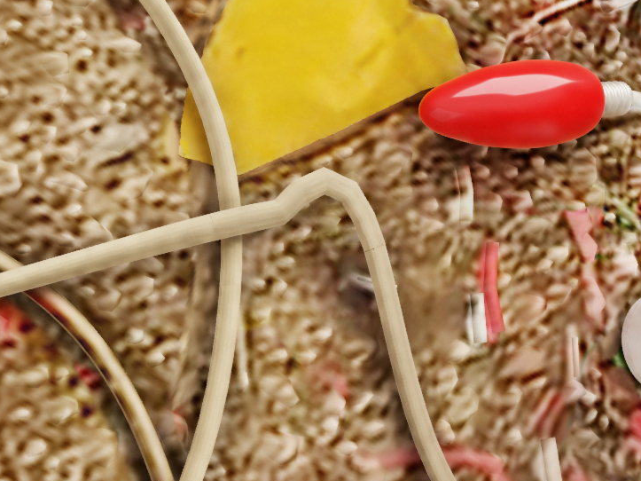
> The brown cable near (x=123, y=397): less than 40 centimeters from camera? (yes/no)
yes
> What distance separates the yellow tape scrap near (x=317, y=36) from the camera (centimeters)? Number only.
26.3
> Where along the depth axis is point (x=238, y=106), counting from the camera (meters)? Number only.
0.254
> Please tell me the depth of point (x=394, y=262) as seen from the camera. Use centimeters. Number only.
26.1
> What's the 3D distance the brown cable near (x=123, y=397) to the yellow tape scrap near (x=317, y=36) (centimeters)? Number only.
10.7
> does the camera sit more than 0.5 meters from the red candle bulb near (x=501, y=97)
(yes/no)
no
